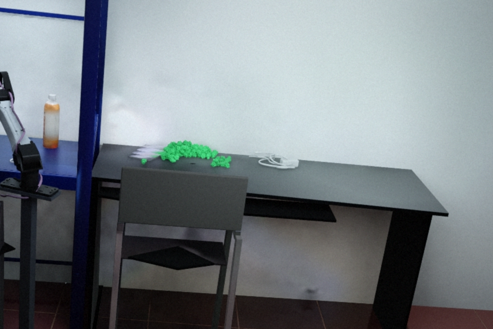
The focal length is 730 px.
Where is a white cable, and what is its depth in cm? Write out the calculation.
Location: (291, 164)
Opposite edges: (253, 155), (298, 165)
Apparent span = sqrt((298 - 253)^2 + (165 - 155)^2) = 46 px
True span: about 20.1 cm
Depth = focal length * true span / apparent span = 730 * 20.1 / 46 = 319.0 cm
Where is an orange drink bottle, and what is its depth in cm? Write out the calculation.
Location: (52, 106)
Opposite edges: (50, 148), (52, 100)
Apparent span = sqrt((52 - 50)^2 + (148 - 100)^2) = 48 px
True span: about 19.9 cm
Depth = focal length * true span / apparent span = 730 * 19.9 / 48 = 302.6 cm
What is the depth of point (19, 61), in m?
2.964
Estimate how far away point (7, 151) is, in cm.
290.2
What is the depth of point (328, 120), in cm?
317.0
